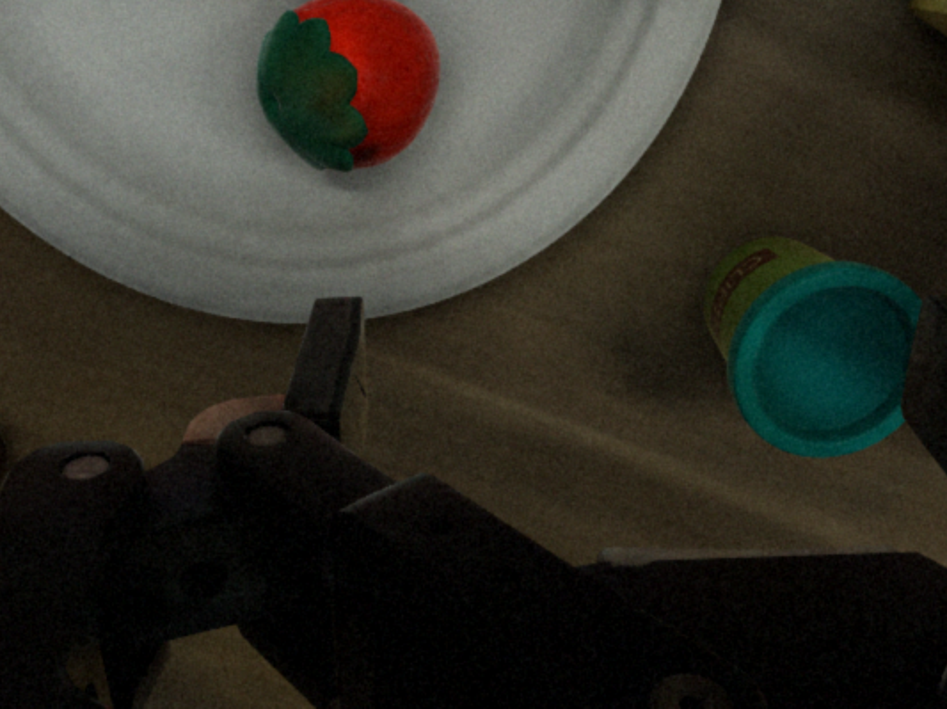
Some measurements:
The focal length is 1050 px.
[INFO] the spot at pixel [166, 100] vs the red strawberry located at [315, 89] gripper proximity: the red strawberry located at [315, 89]
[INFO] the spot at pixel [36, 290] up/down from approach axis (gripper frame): 5 centimeters down
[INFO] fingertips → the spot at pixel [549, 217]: 11 centimeters
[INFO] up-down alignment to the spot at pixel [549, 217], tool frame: 2 centimeters down
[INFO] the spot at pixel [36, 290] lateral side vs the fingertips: left
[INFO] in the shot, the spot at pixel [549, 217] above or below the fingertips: above
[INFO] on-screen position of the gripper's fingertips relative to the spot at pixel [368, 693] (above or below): above
